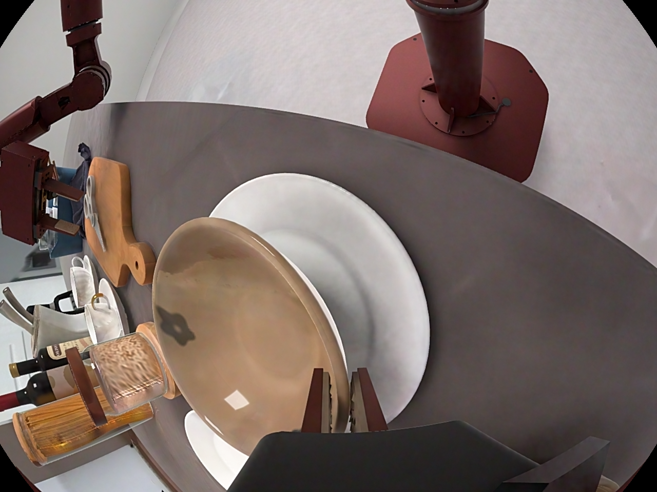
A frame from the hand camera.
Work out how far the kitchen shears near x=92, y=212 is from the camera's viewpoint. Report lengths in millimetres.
about 328 millimetres
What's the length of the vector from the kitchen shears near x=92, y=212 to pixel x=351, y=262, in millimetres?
about 467 millimetres
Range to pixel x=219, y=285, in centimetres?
about 14.8 centimetres
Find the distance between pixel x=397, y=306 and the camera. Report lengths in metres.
about 0.123 metres
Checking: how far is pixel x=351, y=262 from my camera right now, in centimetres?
about 14.0 centimetres
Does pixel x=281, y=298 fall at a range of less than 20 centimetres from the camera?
yes
